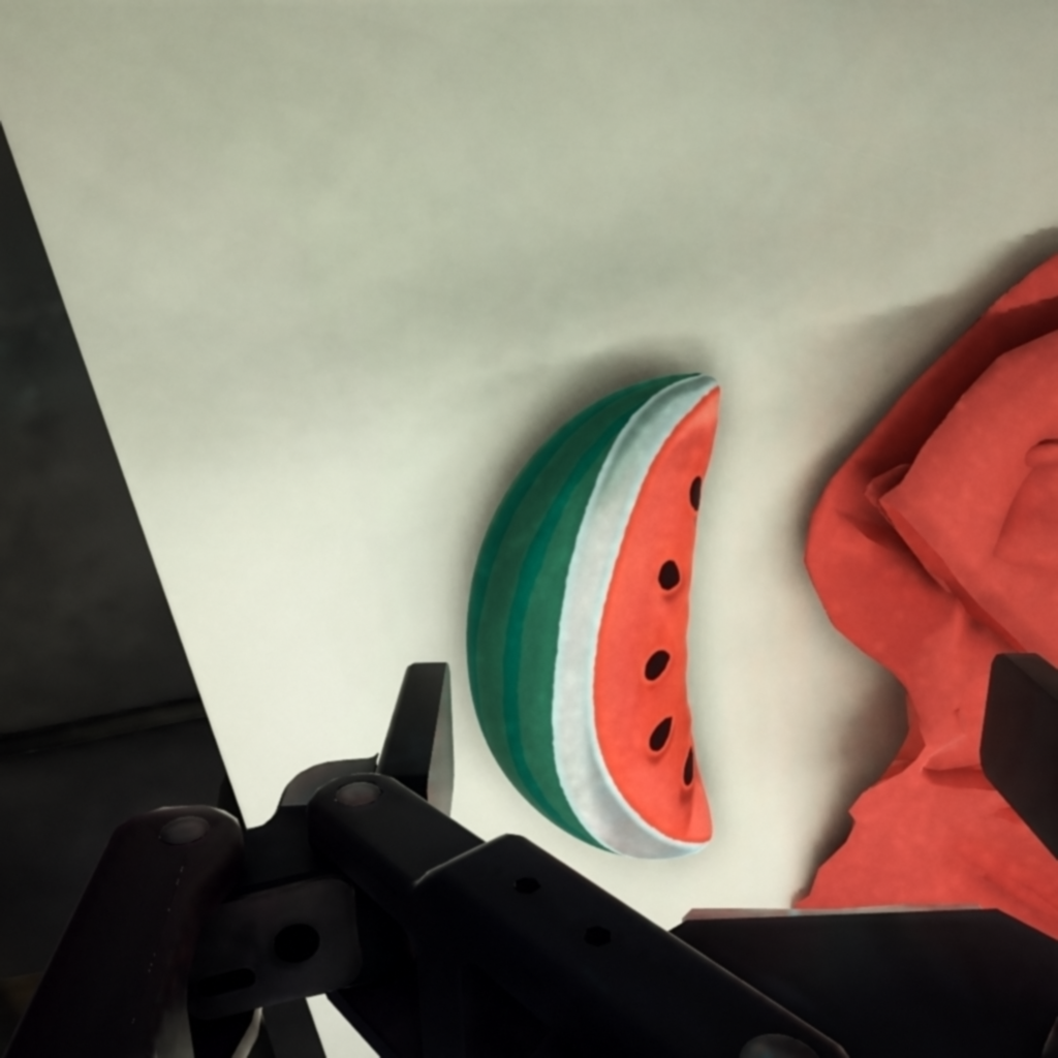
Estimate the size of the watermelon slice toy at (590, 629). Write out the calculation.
Real span ≈ 10.8 cm
Opposite edges: (587, 843), (594, 402)
Span in pixels = sqrt((594 - 587)^2 + (843 - 402)^2) = 441 px
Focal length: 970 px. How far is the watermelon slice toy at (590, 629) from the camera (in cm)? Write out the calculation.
Depth = focal length * real span / span in pixels = 970 * 10.8 / 441 = 23.8 cm
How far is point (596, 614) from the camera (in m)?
0.217
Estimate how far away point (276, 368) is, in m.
0.247
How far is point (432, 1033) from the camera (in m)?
0.095
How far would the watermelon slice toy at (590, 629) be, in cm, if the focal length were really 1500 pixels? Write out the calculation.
Depth = focal length * real span / span in pixels = 1500 * 10.8 / 441 = 36.7 cm
